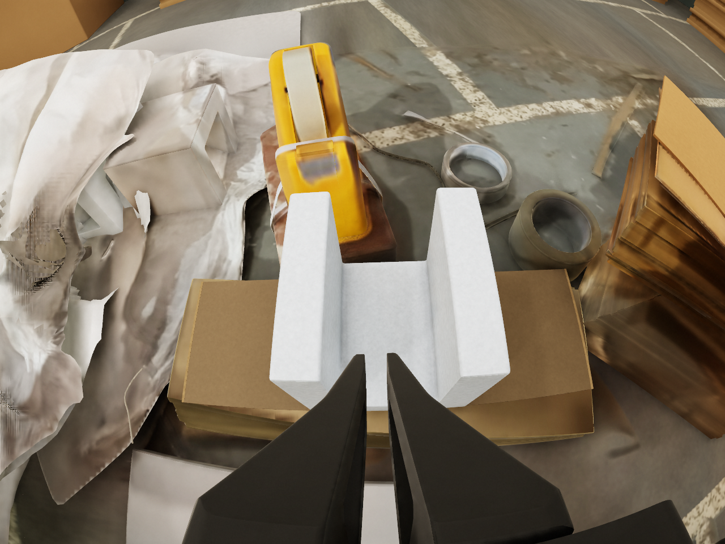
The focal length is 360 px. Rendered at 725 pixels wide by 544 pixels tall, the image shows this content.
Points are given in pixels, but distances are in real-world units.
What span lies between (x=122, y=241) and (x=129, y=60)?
0.828ft

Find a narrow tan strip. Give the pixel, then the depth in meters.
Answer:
(627,104), 0.541 meters

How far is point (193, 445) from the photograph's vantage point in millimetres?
311

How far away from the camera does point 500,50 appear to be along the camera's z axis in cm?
63.5

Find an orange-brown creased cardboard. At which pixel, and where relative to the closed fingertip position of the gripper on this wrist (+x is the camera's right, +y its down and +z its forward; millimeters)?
(703, 144), offset (255, -128, 63)

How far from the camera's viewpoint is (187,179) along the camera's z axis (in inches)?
14.99

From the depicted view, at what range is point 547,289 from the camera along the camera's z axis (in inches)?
12.91

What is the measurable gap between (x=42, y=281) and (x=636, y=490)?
0.71 m

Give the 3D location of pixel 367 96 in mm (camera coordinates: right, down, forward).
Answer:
(9, -292, 556)

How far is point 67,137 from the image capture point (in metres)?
0.29

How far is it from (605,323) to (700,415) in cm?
18.9

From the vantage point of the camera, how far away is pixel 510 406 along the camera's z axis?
0.915 feet

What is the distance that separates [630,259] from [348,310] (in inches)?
8.86

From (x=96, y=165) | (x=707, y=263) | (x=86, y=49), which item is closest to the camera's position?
(x=707, y=263)

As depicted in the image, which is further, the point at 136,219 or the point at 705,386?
the point at 136,219

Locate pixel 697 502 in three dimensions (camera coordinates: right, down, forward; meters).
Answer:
(0.381, 0.262, 0.224)

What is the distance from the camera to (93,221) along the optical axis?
1.371 ft

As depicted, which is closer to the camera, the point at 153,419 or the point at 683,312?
the point at 683,312

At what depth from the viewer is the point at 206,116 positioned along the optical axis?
37.7 cm

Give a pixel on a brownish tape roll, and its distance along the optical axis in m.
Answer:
(527, 245), 0.354 m
